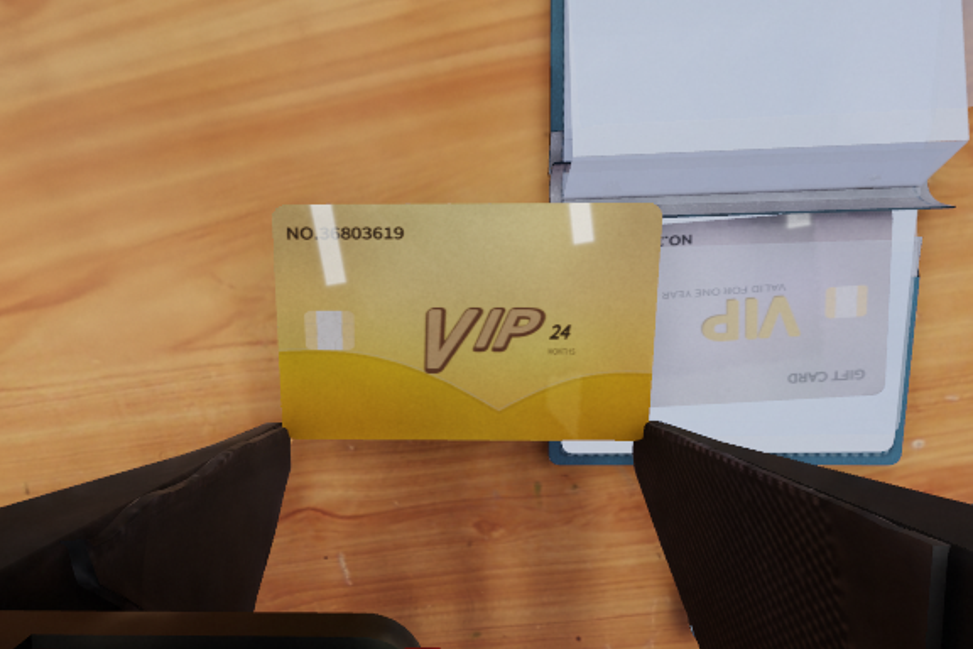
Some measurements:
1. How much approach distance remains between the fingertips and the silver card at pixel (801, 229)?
2.0 cm
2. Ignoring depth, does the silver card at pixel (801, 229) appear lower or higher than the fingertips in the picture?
higher
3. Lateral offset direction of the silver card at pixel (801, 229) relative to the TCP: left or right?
right
